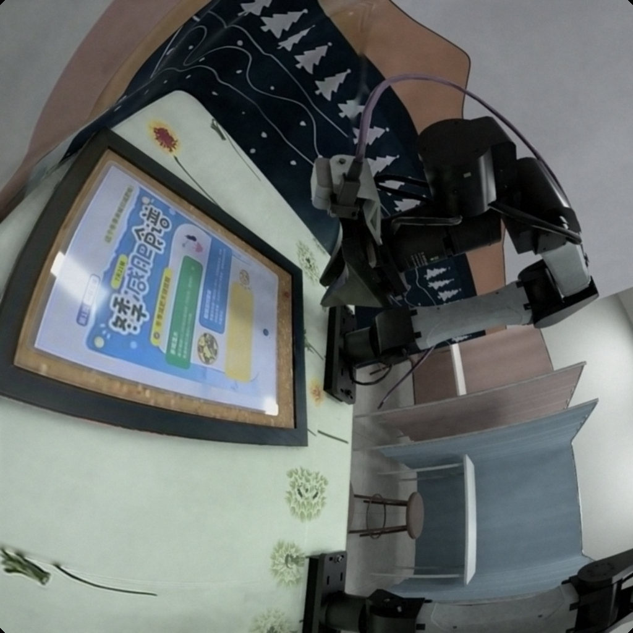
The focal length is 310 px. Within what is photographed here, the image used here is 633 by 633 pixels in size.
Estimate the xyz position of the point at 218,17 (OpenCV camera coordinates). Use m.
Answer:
(-0.106, -0.324, 0.206)

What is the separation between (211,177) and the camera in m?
0.411

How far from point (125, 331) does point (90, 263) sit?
70mm

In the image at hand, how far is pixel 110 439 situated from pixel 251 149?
0.542 metres

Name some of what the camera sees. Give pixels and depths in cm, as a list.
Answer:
- cork board (138, 405): 22.5 cm

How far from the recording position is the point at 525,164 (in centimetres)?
21.2

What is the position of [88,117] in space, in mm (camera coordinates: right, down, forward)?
(-152, -133, 133)

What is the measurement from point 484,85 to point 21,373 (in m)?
0.716

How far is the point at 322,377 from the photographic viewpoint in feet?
1.732

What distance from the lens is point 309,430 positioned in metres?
0.450

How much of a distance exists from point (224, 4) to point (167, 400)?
40.8cm

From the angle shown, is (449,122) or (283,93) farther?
(283,93)

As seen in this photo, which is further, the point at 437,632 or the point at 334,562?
the point at 334,562

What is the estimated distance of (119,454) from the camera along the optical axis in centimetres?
20.6

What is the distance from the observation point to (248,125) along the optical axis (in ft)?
1.632

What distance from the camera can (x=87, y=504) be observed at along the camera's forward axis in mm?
163

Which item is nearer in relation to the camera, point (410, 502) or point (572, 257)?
point (572, 257)

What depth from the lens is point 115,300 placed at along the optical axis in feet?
0.771
